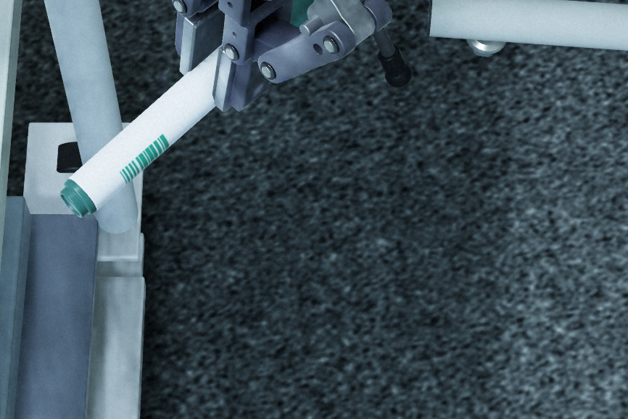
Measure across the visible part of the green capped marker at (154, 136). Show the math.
Actual size ≈ 1.7 cm
Opposite edges: (137, 117), (166, 149)
Size in the image = sqrt((166 - 137)^2 + (149 - 117)^2) = 43 px
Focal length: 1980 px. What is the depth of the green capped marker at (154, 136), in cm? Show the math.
Distance = focal length * actual size / size in the image = 1980 * 1.7 / 43 = 78.3 cm
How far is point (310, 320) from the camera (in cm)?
164.5
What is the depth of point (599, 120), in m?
1.715
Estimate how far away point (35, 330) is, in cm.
158.8
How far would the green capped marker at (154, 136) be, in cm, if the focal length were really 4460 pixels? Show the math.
Distance = focal length * actual size / size in the image = 4460 * 1.7 / 43 = 176.3 cm
